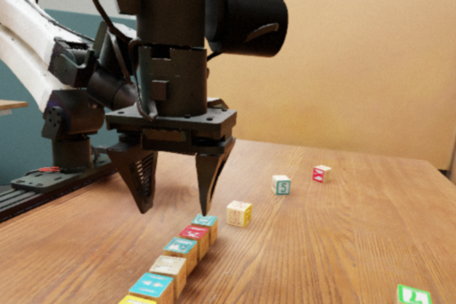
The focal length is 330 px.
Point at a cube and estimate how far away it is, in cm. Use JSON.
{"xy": [195, 232], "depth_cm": 40.9}
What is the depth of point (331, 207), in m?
0.595
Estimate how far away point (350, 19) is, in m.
0.965
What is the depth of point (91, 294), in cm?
33.2
